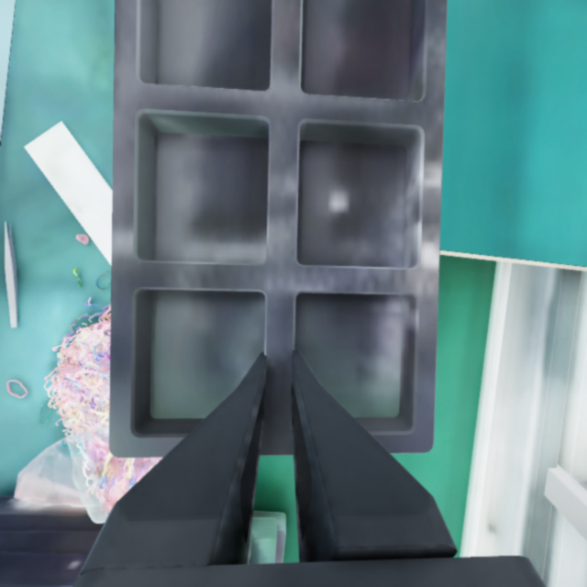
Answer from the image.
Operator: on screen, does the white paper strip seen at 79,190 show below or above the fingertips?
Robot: above
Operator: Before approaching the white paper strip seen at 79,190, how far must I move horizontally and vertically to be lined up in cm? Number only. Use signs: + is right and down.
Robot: (-26.9, -5.8)
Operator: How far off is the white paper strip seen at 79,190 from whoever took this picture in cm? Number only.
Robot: 30.6
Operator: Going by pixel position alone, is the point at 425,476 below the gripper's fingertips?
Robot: yes
